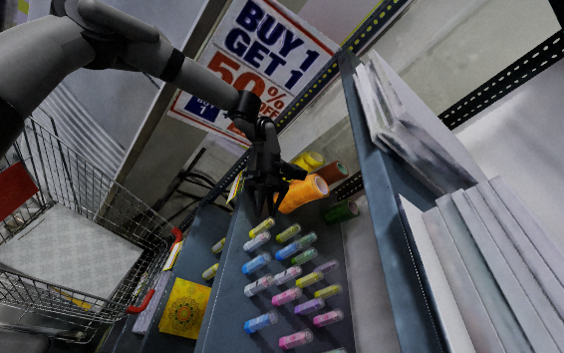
the silver wire shopping cart near (10,186) camera distance: 87.7 centimeters.
direct distance the silver wire shopping cart near (10,186)–the spot at pixel (252,235): 85.3 centimeters.
the spot at pixel (83,240) vs the spot at pixel (497,209) nearer: The spot at pixel (497,209).
the spot at pixel (74,264) or the spot at pixel (560,312) farther away: The spot at pixel (74,264).
sensor-to-spot at pixel (113,289) distance: 103.4 centimeters.
viewer distance to the spot at pixel (252,235): 61.1 centimeters.
depth reading for the spot at pixel (180,333): 76.1 centimeters.
